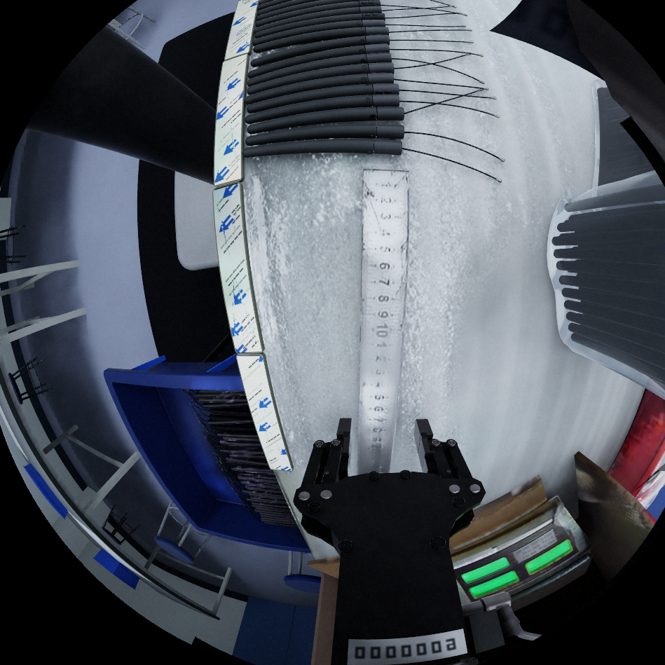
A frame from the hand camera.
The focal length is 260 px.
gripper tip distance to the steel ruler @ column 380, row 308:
0.083m
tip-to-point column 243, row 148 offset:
Left: 0.095m, then up: 0.190m, then forward: 0.014m
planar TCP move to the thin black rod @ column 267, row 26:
Left: 0.089m, then up: 0.309m
